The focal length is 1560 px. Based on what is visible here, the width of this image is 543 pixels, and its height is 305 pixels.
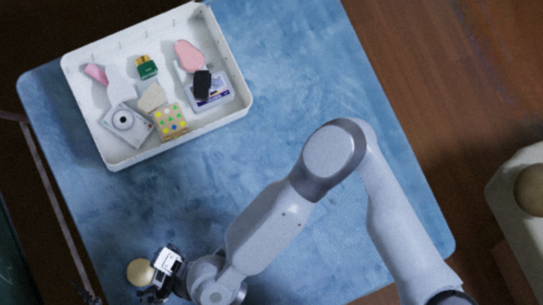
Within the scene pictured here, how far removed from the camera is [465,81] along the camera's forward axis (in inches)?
154.93

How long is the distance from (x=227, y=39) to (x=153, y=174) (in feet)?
1.058

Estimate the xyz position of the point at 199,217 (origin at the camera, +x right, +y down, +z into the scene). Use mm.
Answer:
(-143, 130, 3111)

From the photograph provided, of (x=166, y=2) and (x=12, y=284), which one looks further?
(x=166, y=2)

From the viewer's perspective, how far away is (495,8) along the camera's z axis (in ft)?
13.069

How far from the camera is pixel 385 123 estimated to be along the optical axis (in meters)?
3.179

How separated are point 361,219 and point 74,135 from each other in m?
0.604

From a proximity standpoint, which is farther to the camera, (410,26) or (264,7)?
(410,26)

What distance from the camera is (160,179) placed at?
3.123 m

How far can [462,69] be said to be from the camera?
394.2cm

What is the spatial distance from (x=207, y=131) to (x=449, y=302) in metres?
0.770

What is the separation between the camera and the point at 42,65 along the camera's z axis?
316.1cm

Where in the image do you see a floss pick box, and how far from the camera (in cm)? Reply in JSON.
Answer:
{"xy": [215, 99], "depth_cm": 313.1}

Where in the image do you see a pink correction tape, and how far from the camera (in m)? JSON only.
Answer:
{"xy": [197, 58], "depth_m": 3.136}

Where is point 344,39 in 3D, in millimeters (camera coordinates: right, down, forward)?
(152, -234, 3214)

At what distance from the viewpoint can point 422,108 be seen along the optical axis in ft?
12.838

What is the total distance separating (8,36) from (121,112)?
865 mm

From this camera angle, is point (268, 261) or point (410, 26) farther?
point (410, 26)

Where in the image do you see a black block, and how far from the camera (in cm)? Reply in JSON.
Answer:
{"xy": [200, 80], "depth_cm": 311.4}

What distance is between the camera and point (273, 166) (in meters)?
3.144

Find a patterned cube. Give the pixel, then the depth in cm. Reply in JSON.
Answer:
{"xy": [169, 120], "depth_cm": 309.2}
